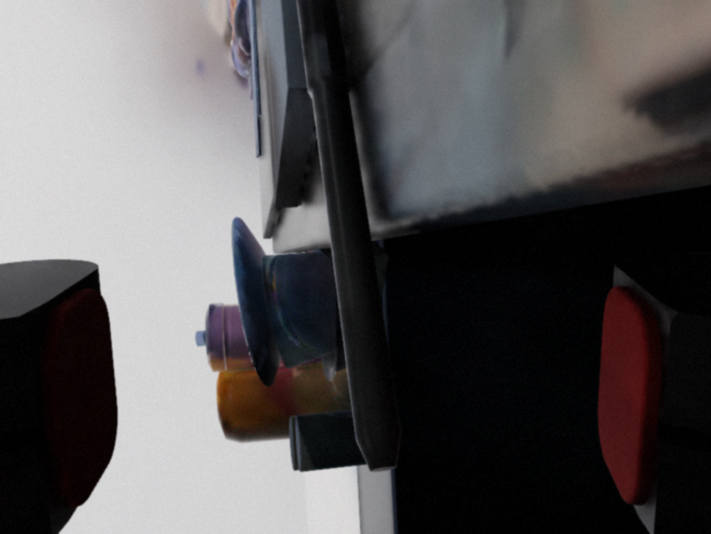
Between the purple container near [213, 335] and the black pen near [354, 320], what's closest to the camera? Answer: The black pen
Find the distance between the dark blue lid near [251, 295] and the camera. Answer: 29.5 inches
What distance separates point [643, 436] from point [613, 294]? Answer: 1.1 inches
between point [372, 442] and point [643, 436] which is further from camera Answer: Point [372, 442]
